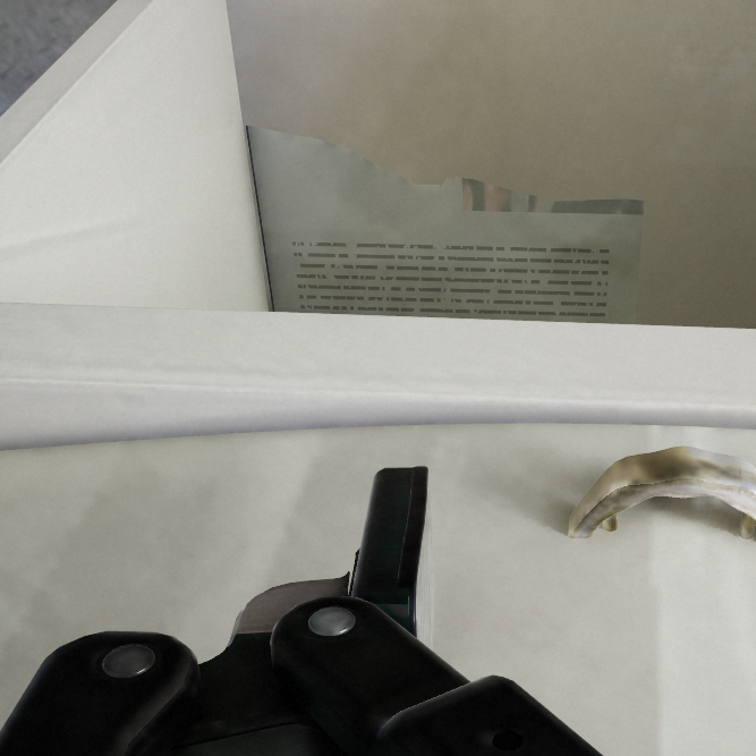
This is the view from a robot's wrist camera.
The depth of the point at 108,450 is 278 mm.
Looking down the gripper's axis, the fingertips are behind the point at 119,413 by 108 mm.
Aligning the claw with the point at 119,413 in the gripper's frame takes 117 mm left and 28 mm down.
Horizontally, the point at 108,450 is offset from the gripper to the left.
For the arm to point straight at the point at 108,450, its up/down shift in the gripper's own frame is 36 mm down.
